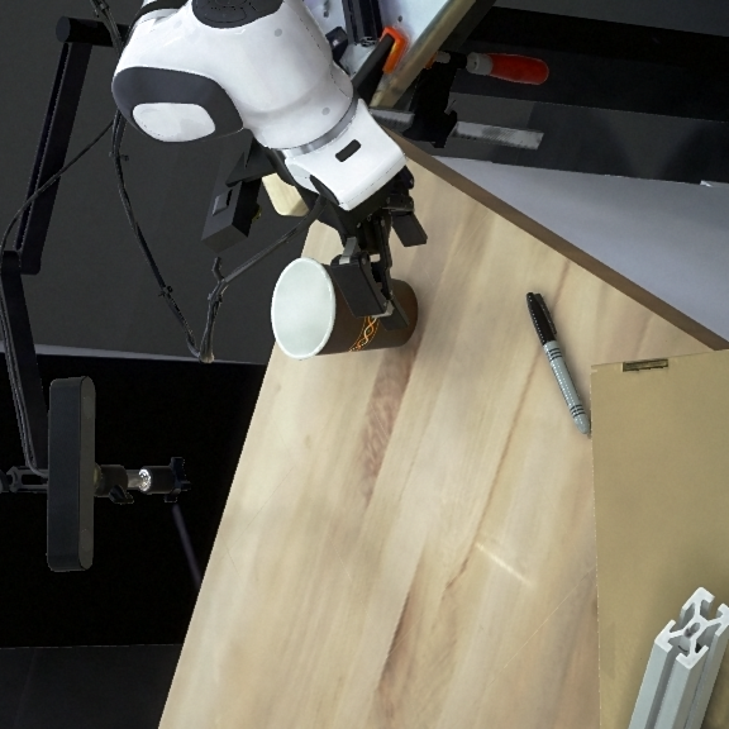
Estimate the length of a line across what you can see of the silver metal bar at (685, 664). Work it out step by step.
Physical span ≈ 5.2 cm
Endpoints: (650, 653), (717, 674)
Span in pixels = √((717 − 650)² + (674 − 653)²) = 70 px
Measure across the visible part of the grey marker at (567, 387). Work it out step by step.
Physical span ≈ 8.7 cm
Endpoints: (549, 341), (586, 434)
Span in pixels = √((586 − 549)² + (434 − 341)²) = 100 px
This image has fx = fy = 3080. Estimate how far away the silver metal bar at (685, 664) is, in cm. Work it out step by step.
Depth = focal length × physical span / span in pixels = 3080 × 5.2 / 70 = 228.8 cm
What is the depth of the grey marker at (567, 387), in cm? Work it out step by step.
Depth = focal length × physical span / span in pixels = 3080 × 8.7 / 100 = 268.0 cm
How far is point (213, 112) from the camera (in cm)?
239.0
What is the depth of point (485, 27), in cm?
302.7
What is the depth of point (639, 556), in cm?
236.5
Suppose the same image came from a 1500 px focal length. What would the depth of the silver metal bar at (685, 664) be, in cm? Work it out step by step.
Depth = focal length × physical span / span in pixels = 1500 × 5.2 / 70 = 111.4 cm
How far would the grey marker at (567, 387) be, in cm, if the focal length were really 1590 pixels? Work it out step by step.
Depth = focal length × physical span / span in pixels = 1590 × 8.7 / 100 = 138.3 cm
